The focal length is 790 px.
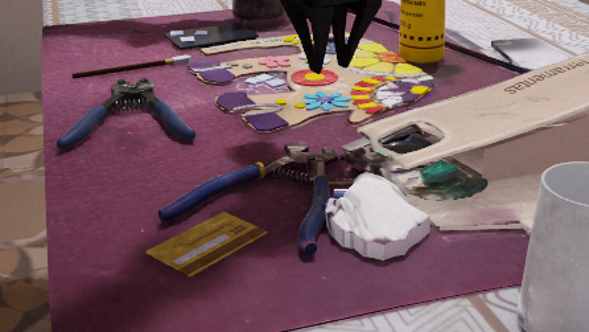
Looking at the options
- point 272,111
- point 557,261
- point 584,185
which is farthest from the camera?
point 272,111

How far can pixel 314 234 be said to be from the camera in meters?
0.64

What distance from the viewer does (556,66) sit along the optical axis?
806mm

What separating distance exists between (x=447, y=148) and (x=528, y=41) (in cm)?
48.4

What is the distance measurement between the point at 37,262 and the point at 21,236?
0.526 ft

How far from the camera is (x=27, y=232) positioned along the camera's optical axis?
223.2cm

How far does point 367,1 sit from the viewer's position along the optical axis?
2.353ft

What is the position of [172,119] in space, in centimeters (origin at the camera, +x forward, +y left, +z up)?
(84.6, 13.1, 5.0)

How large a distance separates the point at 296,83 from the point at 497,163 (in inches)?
13.01

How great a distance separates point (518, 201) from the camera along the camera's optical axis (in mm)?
694

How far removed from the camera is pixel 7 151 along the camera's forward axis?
272.3 centimetres

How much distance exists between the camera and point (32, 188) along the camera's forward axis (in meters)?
2.47

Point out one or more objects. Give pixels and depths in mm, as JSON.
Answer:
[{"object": "mosaic board", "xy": [362, 97], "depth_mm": 924}, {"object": "white cloth", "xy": [358, 216], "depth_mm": 642}, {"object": "blue handled tile nippers", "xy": [134, 90], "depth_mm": 931}, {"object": "black rectangular slab", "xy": [238, 32], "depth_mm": 1171}, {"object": "gold card", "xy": [225, 241], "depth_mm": 647}]

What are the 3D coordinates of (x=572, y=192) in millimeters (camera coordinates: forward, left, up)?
(540, -191, -18)

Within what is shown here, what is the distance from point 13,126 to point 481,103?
8.116 feet

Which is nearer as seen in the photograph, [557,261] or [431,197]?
[557,261]

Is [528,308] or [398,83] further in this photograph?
[398,83]

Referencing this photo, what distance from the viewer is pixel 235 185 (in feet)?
2.40
